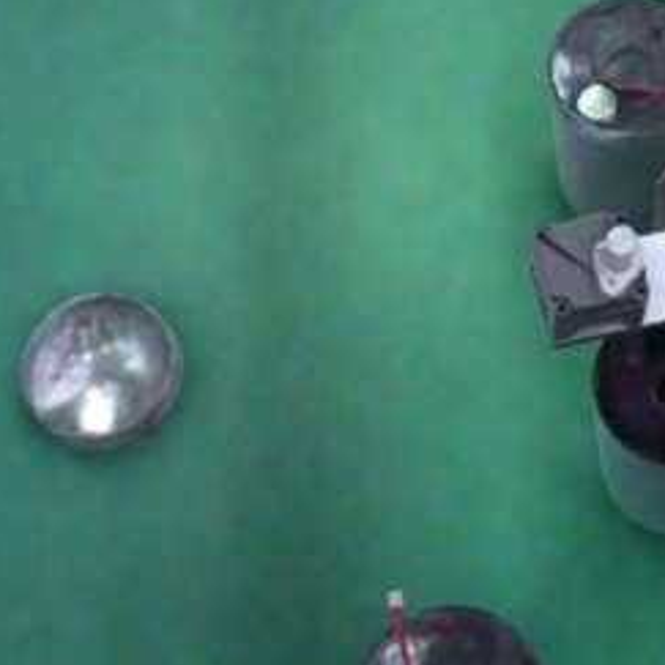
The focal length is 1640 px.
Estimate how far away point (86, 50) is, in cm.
69.2
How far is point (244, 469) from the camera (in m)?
0.616
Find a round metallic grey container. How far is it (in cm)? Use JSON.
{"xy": [116, 395], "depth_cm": 62.2}
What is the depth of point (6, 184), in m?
0.671
